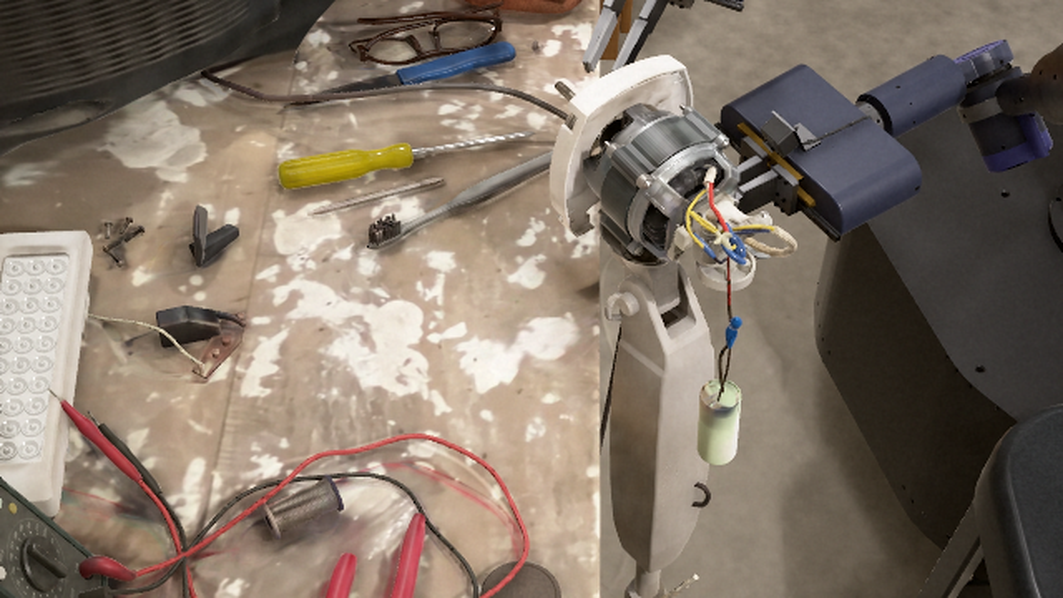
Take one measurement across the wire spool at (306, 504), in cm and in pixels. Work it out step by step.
Actual size ≈ 5.6 cm
Edges: (265, 524), (338, 490)
Size in the image = √((338 - 265)² + (524 - 490)²) = 81 px
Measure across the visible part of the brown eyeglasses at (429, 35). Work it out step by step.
Actual size ≈ 14.0 cm
Edges: (349, 46), (501, 26)
Size in the image = √((501 - 349)² + (46 - 26)²) = 153 px
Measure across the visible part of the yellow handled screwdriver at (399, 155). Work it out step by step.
Actual size ≈ 22.0 cm
Edges: (279, 176), (534, 133)
Size in the image = √((534 - 279)² + (176 - 133)²) = 259 px
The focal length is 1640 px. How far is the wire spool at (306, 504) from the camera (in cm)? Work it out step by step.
Distance = focal length · actual size / size in the image = 1640 · 5.6 / 81 = 113.4 cm
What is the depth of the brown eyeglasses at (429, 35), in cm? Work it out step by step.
Distance = focal length · actual size / size in the image = 1640 · 14.0 / 153 = 150.1 cm
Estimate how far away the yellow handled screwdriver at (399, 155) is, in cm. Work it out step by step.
Distance = focal length · actual size / size in the image = 1640 · 22.0 / 259 = 139.3 cm
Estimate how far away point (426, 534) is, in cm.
115.2
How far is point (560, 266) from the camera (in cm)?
132.4
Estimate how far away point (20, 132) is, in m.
1.321
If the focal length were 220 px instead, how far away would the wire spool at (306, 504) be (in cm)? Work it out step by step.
Distance = focal length · actual size / size in the image = 220 · 5.6 / 81 = 15.2 cm
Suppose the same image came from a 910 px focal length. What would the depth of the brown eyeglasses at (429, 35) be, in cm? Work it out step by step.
Distance = focal length · actual size / size in the image = 910 · 14.0 / 153 = 83.3 cm
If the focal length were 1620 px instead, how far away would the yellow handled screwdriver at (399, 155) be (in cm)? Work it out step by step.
Distance = focal length · actual size / size in the image = 1620 · 22.0 / 259 = 137.6 cm
